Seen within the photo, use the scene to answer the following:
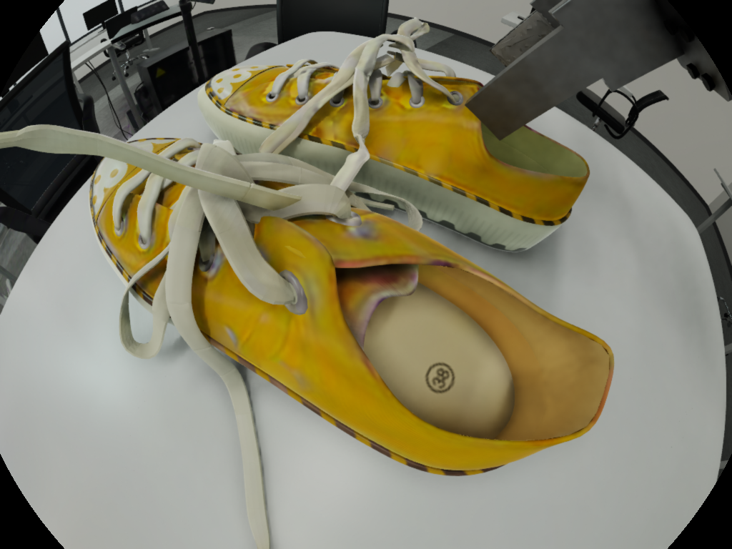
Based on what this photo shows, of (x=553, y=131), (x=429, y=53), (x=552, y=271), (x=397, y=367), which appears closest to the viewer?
(x=397, y=367)

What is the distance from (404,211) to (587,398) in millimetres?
125

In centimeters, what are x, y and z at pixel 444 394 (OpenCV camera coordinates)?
(2.9, 4.4, 9.3)

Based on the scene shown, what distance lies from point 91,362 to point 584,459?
271mm

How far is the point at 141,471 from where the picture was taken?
7.7 cm

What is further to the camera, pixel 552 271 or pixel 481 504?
pixel 552 271

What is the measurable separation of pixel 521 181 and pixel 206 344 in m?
0.14

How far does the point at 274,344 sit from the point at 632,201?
35.7 cm

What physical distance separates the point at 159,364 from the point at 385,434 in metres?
0.11

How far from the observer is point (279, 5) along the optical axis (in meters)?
0.68

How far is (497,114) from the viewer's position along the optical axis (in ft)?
0.22

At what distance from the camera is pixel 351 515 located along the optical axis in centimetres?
8.4

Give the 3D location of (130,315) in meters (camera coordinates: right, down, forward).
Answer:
(-0.124, 0.022, 0.111)

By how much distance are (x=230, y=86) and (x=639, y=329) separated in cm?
31.8

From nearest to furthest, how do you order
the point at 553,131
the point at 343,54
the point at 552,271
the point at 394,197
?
the point at 394,197, the point at 552,271, the point at 553,131, the point at 343,54

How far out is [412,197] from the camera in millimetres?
137

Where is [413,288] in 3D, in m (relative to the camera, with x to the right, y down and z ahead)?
(0.012, 0.003, 0.069)

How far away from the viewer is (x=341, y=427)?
0.239ft

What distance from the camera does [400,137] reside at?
11.6cm

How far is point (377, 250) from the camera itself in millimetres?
60

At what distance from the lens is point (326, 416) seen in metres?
0.07

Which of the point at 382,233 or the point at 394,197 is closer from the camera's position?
the point at 382,233

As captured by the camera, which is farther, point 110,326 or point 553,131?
point 553,131
